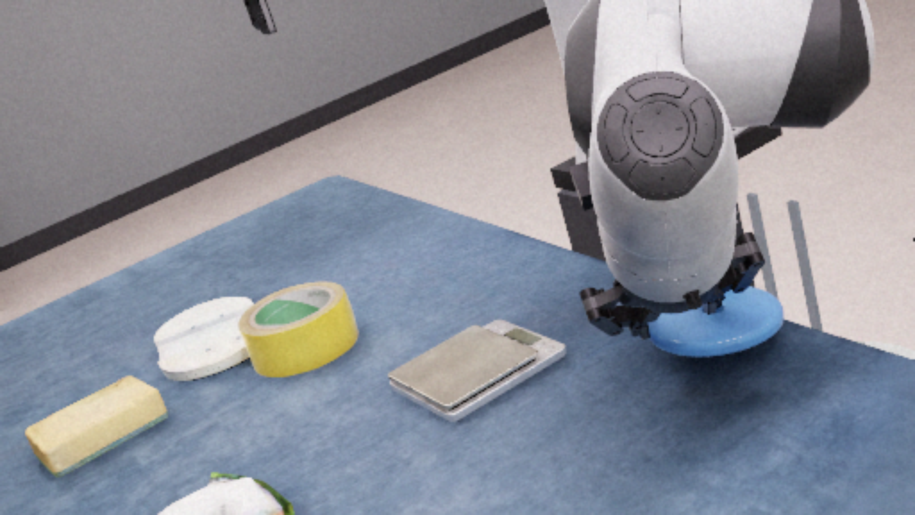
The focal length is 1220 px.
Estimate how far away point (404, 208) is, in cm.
150.6
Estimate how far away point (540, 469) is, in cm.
89.4
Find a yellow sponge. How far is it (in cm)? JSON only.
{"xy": [70, 431], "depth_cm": 111.0}
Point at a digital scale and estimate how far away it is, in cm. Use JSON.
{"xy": [481, 351], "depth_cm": 105.2}
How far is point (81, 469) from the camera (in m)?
1.106
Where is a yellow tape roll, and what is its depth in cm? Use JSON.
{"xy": [317, 320], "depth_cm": 114.6}
